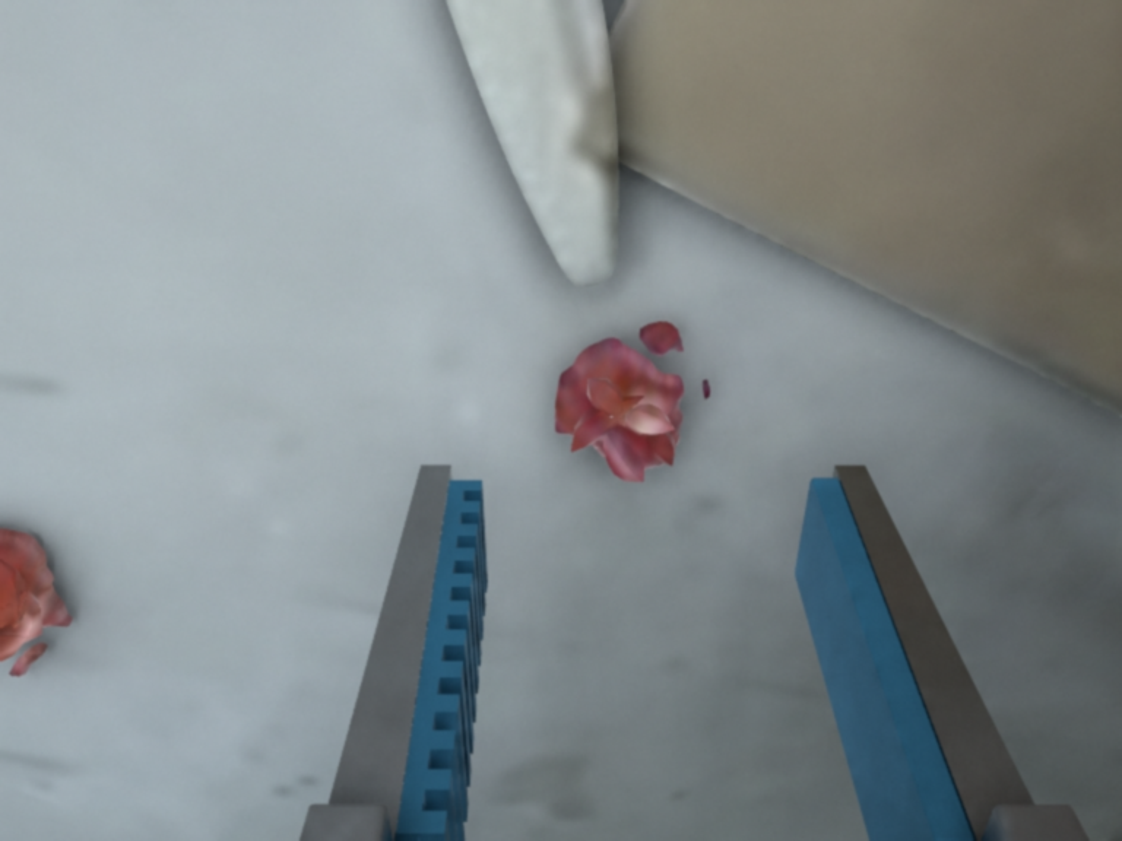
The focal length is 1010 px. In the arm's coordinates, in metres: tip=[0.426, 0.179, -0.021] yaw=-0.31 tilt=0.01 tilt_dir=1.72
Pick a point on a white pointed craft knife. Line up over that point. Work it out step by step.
White pointed craft knife: pixel (542, 70)
Where the gripper would land: (630, 420)
Offset right in the picture ≈ -0.011 m
Offset up in the picture ≈ 0.049 m
Picture right, in the arm's axes = (cos(yaw), sin(yaw)) = (cos(-0.31), sin(-0.31)) = (0.952, -0.305)
Picture up, in the arm's axes = (-sin(yaw), cos(yaw)) = (0.305, 0.952)
Move = offset right · picture right + offset up · picture up = -0.011 · (0.952, -0.305) + 0.049 · (0.305, 0.952) = (0.004, 0.050) m
Goal = tip + move = (0.426, 0.179) + (0.004, 0.050) = (0.430, 0.229) m
Length of the move = √(0.004² + 0.050²) = 0.050 m
Lined up before moving (within 0.02 m)? 0.050 ≥ 0.02, so no
